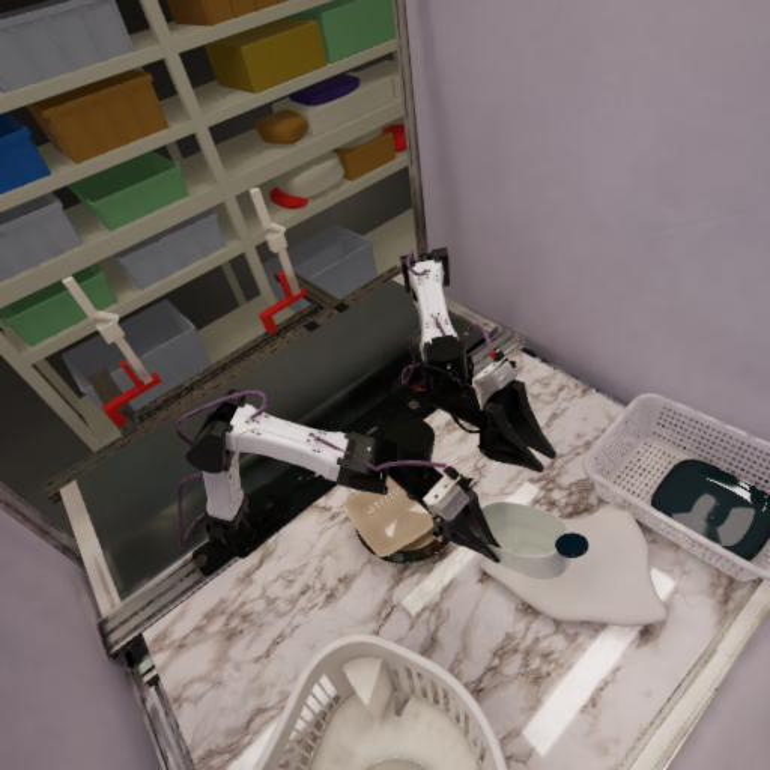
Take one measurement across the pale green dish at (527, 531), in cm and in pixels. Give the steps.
Physical size ≈ 9.8 cm
Edge pixels: (519, 574), (541, 510)
Size in pixels = √((541 − 519)² + (574 − 510)²) = 68 px
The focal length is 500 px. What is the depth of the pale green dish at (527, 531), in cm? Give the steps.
Distance = focal length × physical size ÷ size in pixels = 500 × 9.8 ÷ 68 = 72.1 cm
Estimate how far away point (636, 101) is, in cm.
84.0
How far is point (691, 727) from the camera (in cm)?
75.9
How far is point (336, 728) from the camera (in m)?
0.815
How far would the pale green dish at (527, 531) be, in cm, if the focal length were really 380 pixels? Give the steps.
Distance = focal length × physical size ÷ size in pixels = 380 × 9.8 ÷ 68 = 54.8 cm
